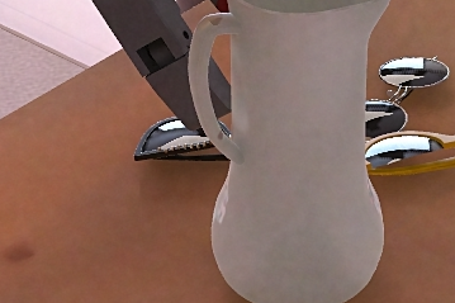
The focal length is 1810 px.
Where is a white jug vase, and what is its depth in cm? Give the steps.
Pixel: (304, 221)
Edges: (200, 122), (364, 130)
Apparent size = sqrt((364 - 200)^2 + (130 - 122)^2) = 164 px
Real size ≈ 9.7 cm
Distance from the camera = focal length * real size / apparent size = 1810 * 9.7 / 164 = 107.1 cm
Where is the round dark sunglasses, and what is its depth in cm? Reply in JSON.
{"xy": [423, 71], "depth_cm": 129.5}
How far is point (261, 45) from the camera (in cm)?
100.4
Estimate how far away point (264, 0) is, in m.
1.059
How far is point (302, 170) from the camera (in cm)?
104.4
